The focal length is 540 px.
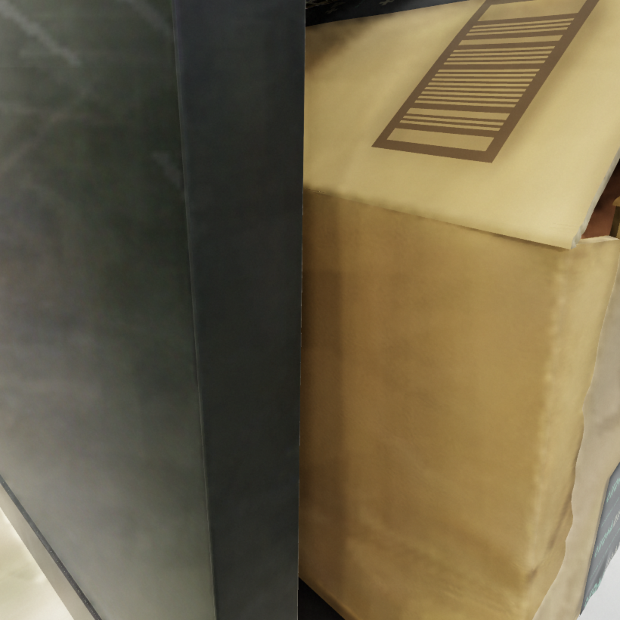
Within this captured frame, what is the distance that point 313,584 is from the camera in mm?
291

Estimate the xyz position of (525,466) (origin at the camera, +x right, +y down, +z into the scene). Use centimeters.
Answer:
(6.2, 4.5, 16.2)

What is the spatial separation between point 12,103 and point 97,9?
0.069m

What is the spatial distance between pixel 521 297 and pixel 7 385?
0.259 metres

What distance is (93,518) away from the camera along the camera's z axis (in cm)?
23.5

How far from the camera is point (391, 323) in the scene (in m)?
0.173

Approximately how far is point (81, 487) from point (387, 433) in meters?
0.135

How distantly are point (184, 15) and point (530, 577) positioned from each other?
0.195m

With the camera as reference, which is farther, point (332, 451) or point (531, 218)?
point (332, 451)

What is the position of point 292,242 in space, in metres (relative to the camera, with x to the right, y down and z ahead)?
(-0.005, -0.018, 0.143)

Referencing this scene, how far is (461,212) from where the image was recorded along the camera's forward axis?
0.446ft

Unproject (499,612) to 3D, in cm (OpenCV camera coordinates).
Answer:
(6.8, 10.9, 20.5)

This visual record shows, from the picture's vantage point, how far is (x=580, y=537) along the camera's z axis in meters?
0.235

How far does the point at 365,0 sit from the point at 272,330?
0.561 feet

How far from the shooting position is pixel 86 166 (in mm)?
143

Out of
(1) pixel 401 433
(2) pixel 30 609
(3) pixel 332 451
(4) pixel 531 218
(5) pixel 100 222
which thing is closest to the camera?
(4) pixel 531 218

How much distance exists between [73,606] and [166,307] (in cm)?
25.4

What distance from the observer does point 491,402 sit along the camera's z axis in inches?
6.23

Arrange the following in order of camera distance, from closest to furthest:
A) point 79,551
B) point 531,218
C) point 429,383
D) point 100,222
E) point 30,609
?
point 531,218
point 100,222
point 429,383
point 79,551
point 30,609

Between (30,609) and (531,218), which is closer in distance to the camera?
(531,218)

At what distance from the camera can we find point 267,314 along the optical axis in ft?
0.474

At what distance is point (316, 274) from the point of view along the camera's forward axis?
18.9 centimetres

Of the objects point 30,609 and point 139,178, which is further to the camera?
point 30,609
